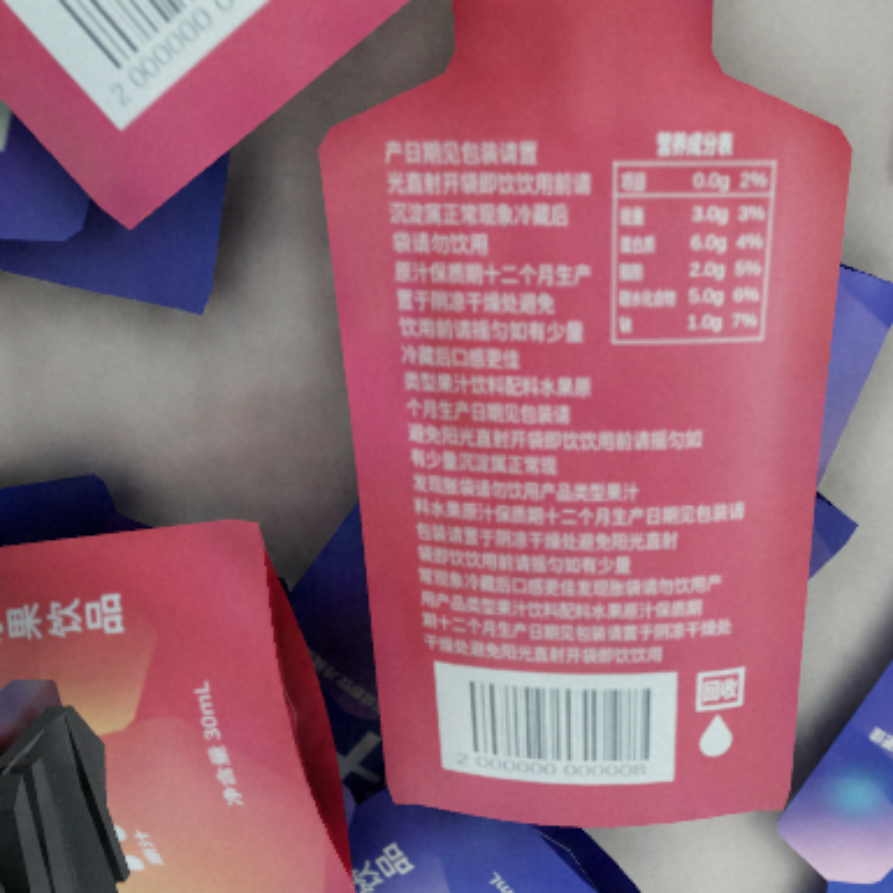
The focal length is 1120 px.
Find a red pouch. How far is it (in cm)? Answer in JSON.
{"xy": [657, 441], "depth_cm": 14.9}
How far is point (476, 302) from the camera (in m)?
0.143
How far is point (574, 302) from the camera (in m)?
0.142
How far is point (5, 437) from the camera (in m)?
0.189
